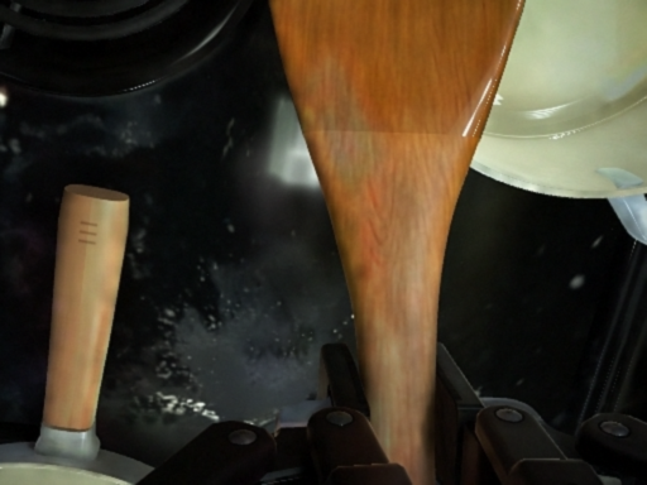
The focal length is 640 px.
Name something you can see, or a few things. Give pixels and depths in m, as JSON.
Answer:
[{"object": "pan", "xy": [78, 224], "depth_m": 0.333}]

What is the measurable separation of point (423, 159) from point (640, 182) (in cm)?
16.4

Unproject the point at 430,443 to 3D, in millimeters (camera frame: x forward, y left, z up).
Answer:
(141, -23, -44)

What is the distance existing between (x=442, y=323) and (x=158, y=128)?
220 millimetres

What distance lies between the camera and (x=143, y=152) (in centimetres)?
37.8

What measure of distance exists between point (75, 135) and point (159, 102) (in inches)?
2.08

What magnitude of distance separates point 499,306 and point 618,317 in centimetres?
8.2

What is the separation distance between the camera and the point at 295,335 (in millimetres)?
423

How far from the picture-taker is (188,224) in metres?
0.394

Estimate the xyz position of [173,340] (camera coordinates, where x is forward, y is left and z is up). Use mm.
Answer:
(417, 97, -63)

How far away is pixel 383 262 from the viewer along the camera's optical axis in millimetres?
154

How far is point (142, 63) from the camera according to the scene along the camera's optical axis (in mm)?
359

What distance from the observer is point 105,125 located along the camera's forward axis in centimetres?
37.1

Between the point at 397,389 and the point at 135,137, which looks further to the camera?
the point at 135,137

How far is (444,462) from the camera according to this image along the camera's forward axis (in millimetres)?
142

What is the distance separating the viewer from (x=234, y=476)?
10.4 centimetres

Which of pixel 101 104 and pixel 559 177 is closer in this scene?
pixel 559 177

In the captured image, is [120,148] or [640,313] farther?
[640,313]
